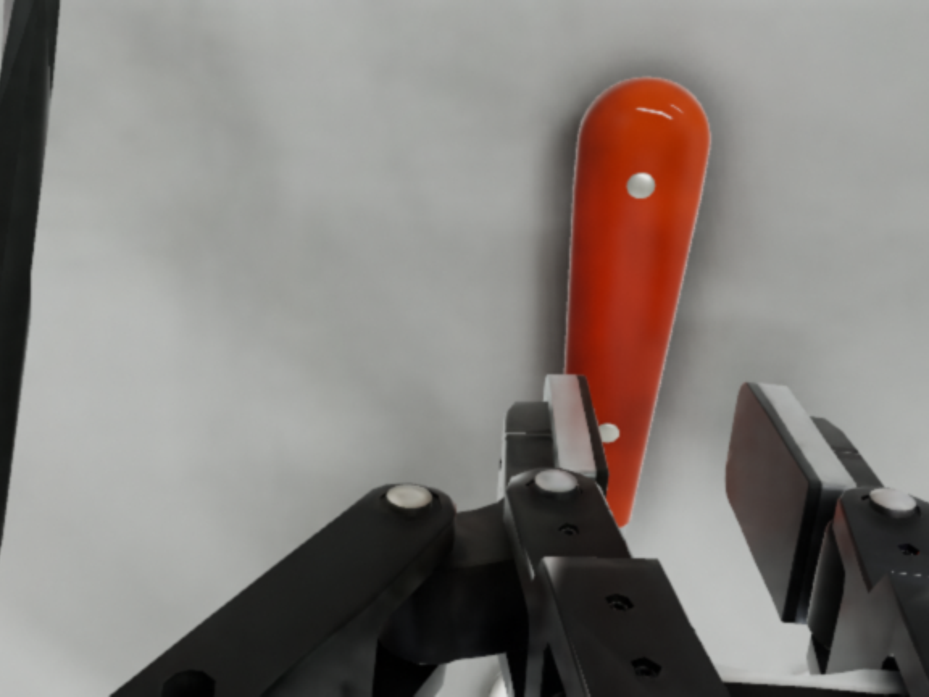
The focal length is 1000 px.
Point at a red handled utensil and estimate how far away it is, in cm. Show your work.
Position in the image: (628, 155)
Opposite edges: (567, 293), (675, 312)
Size in pixels = √((675 − 567)² + (312 − 293)²) = 110 px
Actual size ≈ 1.9 cm
Distance = focal length × actual size ÷ size in pixels = 1000 × 1.9 ÷ 110 = 17.3 cm
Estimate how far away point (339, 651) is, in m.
0.100
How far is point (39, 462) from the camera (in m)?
0.217
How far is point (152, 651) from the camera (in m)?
0.248
